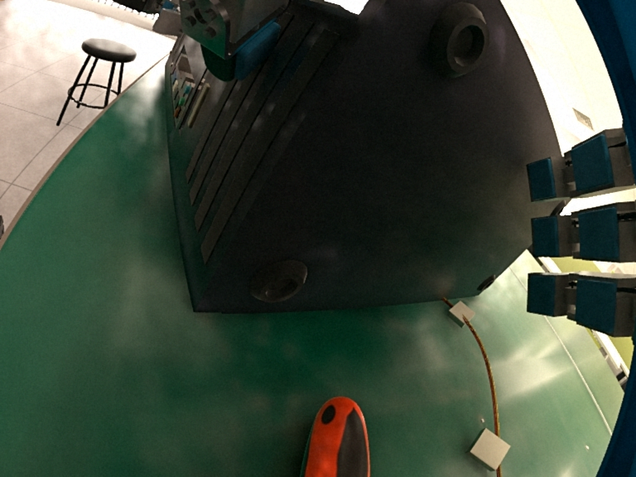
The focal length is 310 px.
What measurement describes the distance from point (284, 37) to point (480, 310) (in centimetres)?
37.1

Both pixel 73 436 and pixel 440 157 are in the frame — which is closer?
pixel 73 436

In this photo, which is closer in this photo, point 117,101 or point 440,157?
point 440,157

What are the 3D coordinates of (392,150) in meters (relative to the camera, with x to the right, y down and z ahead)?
(0.028, -0.034, 0.114)

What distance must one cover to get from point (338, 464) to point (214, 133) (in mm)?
155

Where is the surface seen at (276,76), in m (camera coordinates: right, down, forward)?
(-0.015, -0.059, 0.104)

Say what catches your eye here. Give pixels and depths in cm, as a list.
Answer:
- loose cable (481,453): 15.0 cm

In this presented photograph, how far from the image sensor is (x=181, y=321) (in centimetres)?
13.1

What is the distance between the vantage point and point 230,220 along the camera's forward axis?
0.117m

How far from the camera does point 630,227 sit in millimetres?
87

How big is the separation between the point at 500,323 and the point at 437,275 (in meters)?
0.211

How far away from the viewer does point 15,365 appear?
68 millimetres

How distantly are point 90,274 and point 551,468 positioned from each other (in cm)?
39.2

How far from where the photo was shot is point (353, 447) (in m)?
0.100

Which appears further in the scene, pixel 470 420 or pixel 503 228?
pixel 503 228

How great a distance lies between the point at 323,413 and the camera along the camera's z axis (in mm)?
117

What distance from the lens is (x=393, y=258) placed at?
0.597ft

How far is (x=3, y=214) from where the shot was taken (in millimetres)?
716
